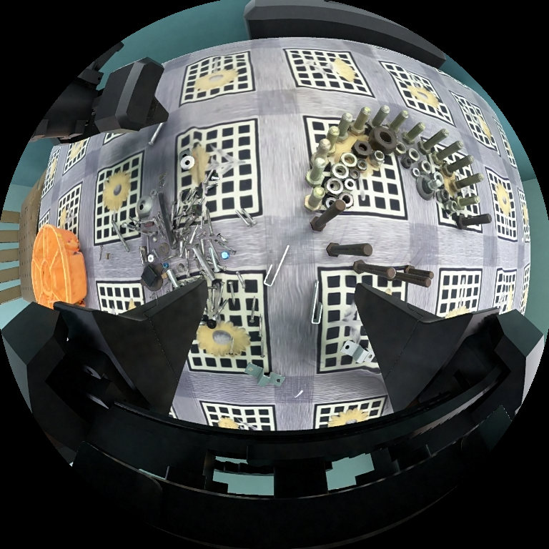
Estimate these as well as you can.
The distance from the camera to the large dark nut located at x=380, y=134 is 6.4 inches.
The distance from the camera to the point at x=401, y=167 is 7.0 inches.
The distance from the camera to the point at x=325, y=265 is 7.8 inches.
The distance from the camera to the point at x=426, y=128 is 6.4 inches.
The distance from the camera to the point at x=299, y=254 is 7.8 inches.
